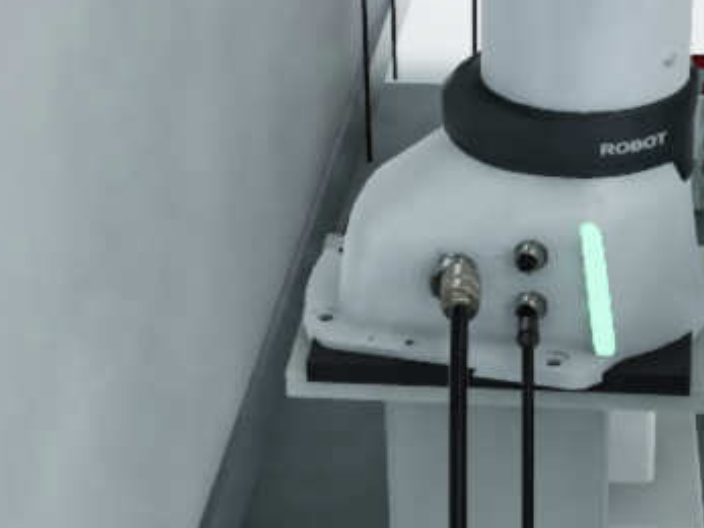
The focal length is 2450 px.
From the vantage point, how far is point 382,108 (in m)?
3.13

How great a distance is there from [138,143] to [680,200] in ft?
2.26

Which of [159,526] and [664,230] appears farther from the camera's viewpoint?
[159,526]

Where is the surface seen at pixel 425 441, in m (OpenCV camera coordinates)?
(0.040, 0.098, 1.347)

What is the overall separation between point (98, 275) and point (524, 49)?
0.62m

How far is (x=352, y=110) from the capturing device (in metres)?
2.93

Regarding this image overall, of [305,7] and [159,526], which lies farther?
[305,7]

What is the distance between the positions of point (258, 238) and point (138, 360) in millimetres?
508

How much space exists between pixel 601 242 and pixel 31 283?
485 mm

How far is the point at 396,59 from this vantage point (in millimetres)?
3192

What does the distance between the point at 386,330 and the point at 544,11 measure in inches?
8.00

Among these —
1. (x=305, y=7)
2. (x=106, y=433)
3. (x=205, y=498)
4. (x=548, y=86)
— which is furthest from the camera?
(x=305, y=7)

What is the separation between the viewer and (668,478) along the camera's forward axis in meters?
2.33

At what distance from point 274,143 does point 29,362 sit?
0.90 metres

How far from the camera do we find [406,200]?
4.279ft

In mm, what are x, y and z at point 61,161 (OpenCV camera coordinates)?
(-198, -70, 1673)

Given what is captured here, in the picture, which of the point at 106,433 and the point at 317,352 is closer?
the point at 317,352

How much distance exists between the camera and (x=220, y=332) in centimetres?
224.1

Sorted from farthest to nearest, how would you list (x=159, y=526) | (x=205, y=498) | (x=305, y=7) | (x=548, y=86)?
(x=305, y=7) > (x=205, y=498) > (x=159, y=526) > (x=548, y=86)

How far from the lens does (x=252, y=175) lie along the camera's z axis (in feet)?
7.78

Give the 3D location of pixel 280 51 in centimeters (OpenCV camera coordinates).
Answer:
(-7.2, -21.6, 250.0)

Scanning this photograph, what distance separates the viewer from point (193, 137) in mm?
2096

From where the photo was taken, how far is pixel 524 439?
1.23 meters
